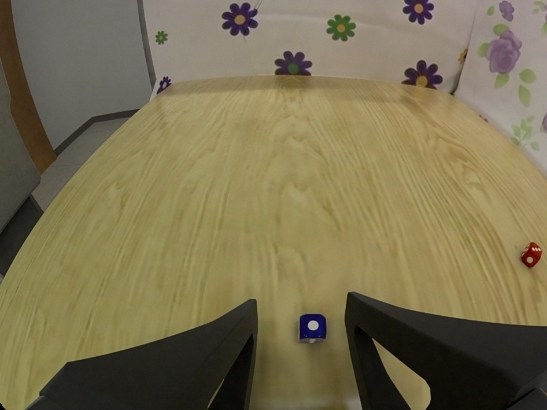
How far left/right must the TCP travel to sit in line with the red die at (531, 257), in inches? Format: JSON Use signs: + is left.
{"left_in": -6.9}
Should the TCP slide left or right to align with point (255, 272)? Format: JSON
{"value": "left"}
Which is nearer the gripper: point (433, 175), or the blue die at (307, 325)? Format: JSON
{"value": "blue die at (307, 325)"}
